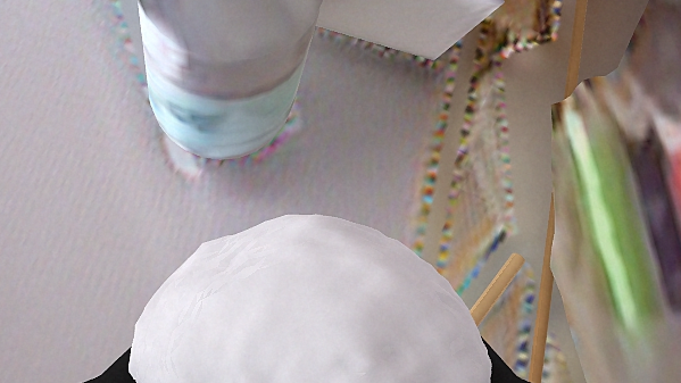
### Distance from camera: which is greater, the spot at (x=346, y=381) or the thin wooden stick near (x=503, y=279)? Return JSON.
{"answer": "thin wooden stick near (x=503, y=279)"}

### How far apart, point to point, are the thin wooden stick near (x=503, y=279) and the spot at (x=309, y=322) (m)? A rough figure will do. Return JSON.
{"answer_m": 0.14}

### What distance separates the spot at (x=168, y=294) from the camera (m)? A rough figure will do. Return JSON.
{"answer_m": 0.15}

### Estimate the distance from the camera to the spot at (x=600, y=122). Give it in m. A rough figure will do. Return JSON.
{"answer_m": 0.27}

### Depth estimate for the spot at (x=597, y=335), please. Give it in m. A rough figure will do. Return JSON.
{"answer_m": 0.25}

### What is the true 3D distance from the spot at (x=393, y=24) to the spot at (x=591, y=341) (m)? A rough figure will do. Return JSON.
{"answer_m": 0.11}

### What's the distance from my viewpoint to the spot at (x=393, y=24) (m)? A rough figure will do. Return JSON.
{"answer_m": 0.26}

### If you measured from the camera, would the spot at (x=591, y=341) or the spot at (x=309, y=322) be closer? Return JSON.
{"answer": "spot at (x=309, y=322)"}

